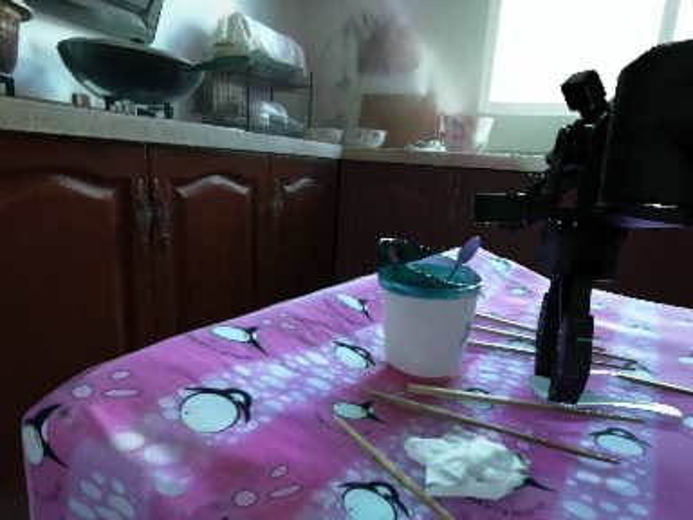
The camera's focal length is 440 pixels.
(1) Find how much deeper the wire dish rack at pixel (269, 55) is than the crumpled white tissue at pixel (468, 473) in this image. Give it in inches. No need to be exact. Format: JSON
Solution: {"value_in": 59}
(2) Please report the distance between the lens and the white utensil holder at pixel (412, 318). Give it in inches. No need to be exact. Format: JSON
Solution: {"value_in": 19}
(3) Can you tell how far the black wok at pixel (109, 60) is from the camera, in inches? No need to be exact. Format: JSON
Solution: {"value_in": 44}
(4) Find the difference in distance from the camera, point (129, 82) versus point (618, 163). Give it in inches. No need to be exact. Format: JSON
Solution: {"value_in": 33}
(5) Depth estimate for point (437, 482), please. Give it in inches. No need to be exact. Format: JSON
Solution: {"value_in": 13}
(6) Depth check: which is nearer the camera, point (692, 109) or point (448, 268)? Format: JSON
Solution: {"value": "point (692, 109)"}
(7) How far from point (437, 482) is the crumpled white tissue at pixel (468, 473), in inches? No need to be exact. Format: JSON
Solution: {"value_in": 1}
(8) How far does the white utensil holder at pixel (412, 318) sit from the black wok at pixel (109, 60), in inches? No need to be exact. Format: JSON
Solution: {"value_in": 41}
